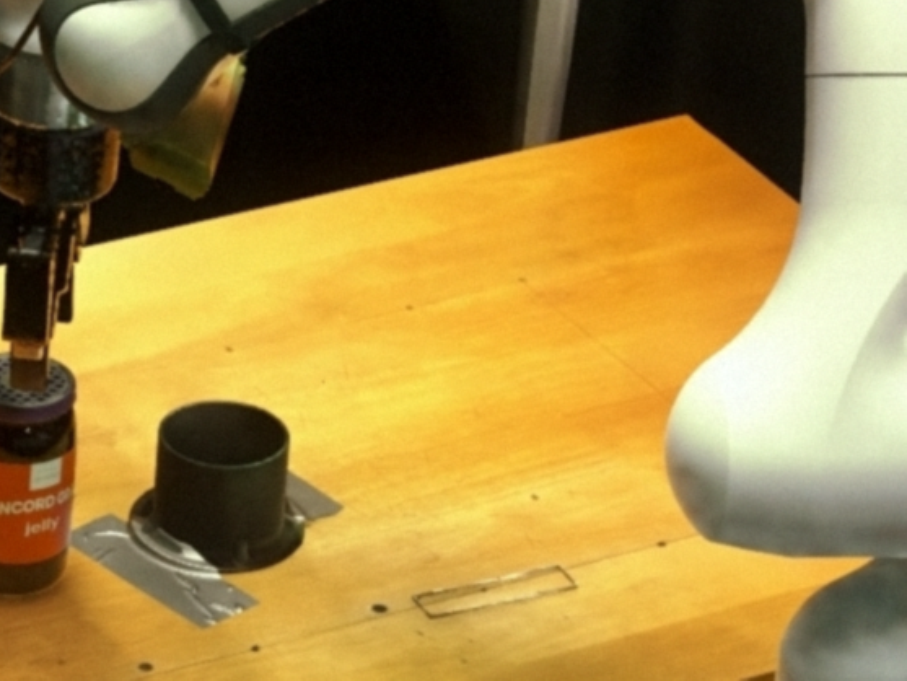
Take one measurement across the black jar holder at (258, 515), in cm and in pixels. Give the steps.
Actual size ~ 13.8 cm
Opposite edges: (147, 594), (284, 424)
Apparent size = sqrt((284 - 147)**2 + (594 - 424)**2) = 218 px
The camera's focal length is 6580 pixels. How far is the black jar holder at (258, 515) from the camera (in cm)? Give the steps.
Distance from the camera = focal length * actual size / apparent size = 6580 * 13.8 / 218 = 416.5 cm
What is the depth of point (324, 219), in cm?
433.4
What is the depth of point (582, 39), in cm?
461.8
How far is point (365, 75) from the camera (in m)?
4.667
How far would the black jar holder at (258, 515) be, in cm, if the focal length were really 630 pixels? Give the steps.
Distance from the camera = focal length * actual size / apparent size = 630 * 13.8 / 218 = 39.9 cm
